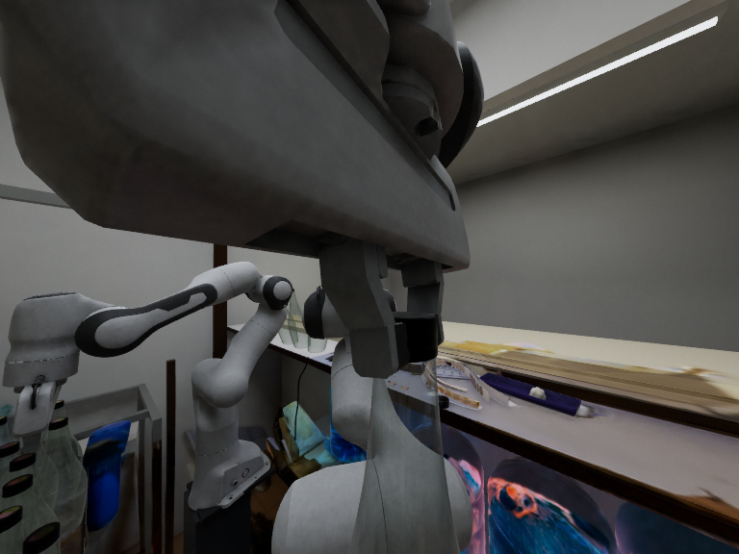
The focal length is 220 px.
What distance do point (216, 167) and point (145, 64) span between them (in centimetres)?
1.2

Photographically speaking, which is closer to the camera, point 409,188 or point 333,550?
point 409,188

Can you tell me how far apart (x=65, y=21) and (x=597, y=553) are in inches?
34.10

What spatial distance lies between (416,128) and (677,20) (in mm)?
1150

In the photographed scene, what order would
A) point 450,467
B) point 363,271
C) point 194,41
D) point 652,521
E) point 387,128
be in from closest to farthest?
point 194,41 → point 363,271 → point 387,128 → point 450,467 → point 652,521

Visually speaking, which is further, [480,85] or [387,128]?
[480,85]

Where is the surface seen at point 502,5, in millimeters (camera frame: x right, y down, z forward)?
(501, -1022, 830)

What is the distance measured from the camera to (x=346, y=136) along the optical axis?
6.0 cm

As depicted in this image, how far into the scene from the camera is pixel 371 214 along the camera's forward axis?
0.064m

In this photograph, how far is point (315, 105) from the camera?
51 mm

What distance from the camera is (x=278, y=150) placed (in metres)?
0.040

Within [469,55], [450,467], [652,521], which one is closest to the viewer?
[469,55]

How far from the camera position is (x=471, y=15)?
90.0 centimetres

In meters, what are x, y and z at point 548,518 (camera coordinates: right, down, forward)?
(0.390, 0.527, 0.480)

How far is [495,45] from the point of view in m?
0.845

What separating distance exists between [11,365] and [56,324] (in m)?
0.088

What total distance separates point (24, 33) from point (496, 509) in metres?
0.874

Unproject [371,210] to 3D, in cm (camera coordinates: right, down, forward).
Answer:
(0.1, -1.9, 6.4)

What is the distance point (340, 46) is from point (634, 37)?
1.164 meters

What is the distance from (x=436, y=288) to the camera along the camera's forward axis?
0.417ft

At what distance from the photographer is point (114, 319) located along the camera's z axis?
1.500 feet

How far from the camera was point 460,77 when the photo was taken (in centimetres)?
9.8

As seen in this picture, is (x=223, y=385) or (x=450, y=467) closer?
(x=450, y=467)
